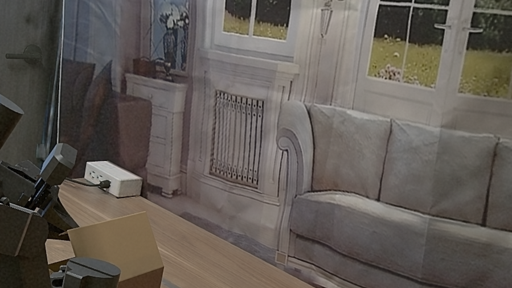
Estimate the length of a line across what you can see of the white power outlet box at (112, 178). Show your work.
Real size ≈ 15.7 cm
Opposite edges: (86, 165), (140, 193)
Size in pixels = √((140 - 86)² + (193 - 165)²) = 61 px
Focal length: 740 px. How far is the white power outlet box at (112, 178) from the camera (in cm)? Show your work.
Depth = focal length · real size / size in pixels = 740 · 15.7 / 61 = 190.5 cm
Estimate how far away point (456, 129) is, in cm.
120.8
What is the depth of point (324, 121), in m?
1.415
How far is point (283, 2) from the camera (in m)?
1.438
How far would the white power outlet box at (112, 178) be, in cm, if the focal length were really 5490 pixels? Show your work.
Depth = focal length · real size / size in pixels = 5490 · 15.7 / 61 = 1413.0 cm
